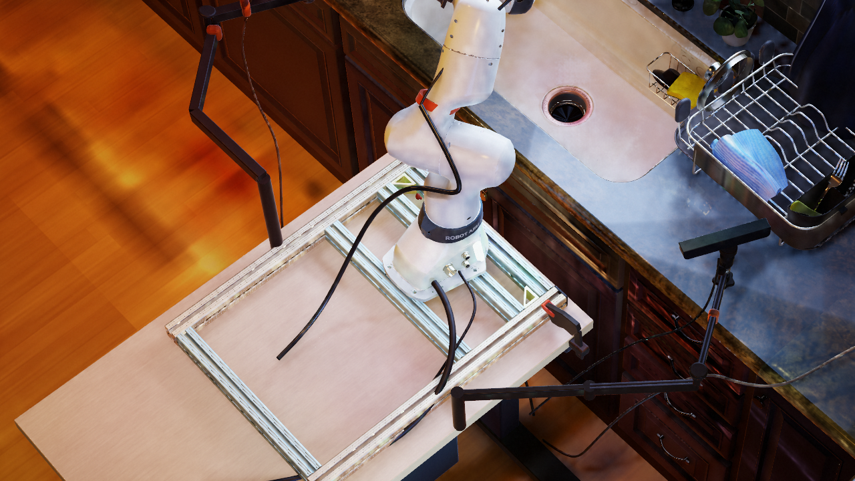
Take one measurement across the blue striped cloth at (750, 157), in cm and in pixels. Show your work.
Actual span ≈ 16.0 cm
Endpoints: (728, 135), (783, 189)
Apparent span = √((783 − 728)² + (189 − 135)²) = 77 px
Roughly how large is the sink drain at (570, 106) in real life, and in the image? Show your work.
Actual span ≈ 11.4 cm
Endpoints: (542, 106), (592, 106)
Apparent span = 592 − 542 = 50 px
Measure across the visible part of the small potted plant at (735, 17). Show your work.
Actual span ≈ 8.1 cm
Endpoints: (720, 11), (754, 26)
Apparent span = √((754 − 720)² + (26 − 11)²) = 37 px
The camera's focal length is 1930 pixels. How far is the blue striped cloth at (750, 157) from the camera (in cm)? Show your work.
Distance = focal length × actual span / apparent span = 1930 × 16.0 / 77 = 401.0 cm
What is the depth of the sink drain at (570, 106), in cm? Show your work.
Distance = focal length × actual span / apparent span = 1930 × 11.4 / 50 = 440.0 cm
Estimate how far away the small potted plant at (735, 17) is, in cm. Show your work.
Distance = focal length × actual span / apparent span = 1930 × 8.1 / 37 = 422.5 cm
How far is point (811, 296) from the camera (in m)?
3.825
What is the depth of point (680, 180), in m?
3.992
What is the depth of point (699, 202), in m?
3.960
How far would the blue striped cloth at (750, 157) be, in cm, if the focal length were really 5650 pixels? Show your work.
Distance = focal length × actual span / apparent span = 5650 × 16.0 / 77 = 1174.0 cm
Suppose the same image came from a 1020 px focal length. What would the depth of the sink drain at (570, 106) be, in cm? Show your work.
Distance = focal length × actual span / apparent span = 1020 × 11.4 / 50 = 232.6 cm
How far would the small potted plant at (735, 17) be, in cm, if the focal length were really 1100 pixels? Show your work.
Distance = focal length × actual span / apparent span = 1100 × 8.1 / 37 = 240.8 cm
